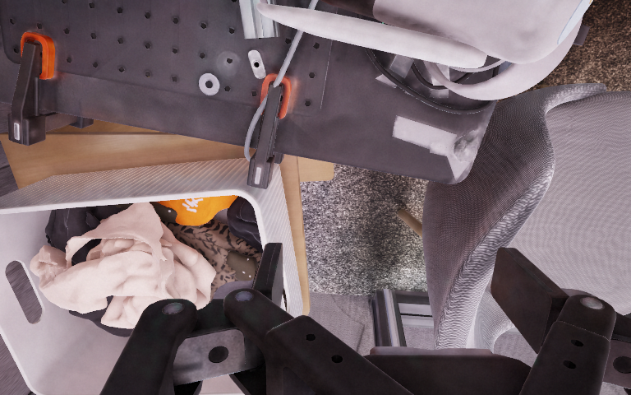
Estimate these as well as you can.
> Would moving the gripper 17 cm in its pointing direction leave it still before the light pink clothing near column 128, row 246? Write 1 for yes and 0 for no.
1
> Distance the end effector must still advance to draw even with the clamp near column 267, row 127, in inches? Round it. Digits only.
8
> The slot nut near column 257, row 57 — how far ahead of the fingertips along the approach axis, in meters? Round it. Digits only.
0.22
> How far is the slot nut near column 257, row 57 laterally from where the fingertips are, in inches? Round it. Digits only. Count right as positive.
-3
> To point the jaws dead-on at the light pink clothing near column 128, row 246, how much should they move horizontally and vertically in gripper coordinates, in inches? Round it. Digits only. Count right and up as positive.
[-10, -5]
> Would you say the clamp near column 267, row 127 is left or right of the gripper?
left
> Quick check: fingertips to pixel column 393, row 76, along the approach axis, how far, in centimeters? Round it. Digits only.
22
